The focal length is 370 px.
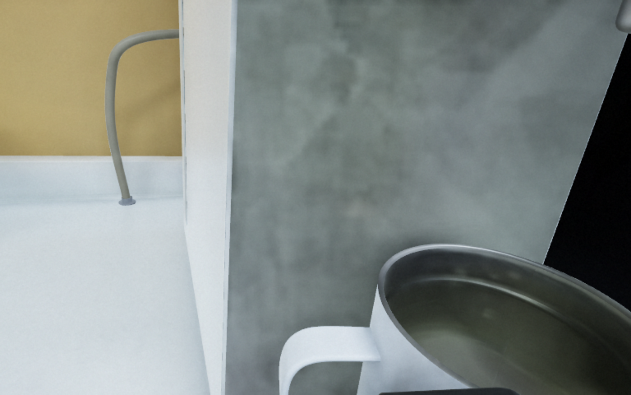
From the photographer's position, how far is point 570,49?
6.09 inches

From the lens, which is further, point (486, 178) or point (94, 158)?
point (94, 158)

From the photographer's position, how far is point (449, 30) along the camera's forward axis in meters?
0.13

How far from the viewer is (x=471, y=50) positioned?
0.14m

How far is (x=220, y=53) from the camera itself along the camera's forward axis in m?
0.12

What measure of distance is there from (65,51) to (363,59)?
0.41 m

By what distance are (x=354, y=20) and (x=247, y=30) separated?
0.04 meters

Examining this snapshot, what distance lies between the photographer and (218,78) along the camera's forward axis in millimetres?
126

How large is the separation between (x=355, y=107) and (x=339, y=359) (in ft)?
0.27

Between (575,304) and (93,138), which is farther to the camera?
(93,138)

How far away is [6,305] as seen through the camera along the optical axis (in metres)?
0.26

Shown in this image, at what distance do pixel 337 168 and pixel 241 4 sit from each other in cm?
6.0

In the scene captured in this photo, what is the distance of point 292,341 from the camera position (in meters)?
0.12

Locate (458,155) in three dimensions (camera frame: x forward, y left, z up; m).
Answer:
(0.153, -0.059, 0.018)

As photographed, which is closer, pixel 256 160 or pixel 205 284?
pixel 256 160

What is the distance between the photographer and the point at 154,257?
13.23 inches

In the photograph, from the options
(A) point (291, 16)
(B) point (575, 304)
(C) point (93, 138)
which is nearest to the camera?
(A) point (291, 16)

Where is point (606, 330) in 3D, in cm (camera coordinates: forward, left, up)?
(12.5, -9.9, -4.5)

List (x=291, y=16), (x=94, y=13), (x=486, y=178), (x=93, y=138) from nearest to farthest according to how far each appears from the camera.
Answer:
(x=291, y=16) → (x=486, y=178) → (x=94, y=13) → (x=93, y=138)

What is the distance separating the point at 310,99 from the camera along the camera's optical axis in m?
0.12

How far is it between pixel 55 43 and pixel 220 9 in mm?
377

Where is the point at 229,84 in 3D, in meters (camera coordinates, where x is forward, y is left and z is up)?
(0.109, 0.026, 0.034)

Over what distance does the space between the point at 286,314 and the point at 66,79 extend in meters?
0.40
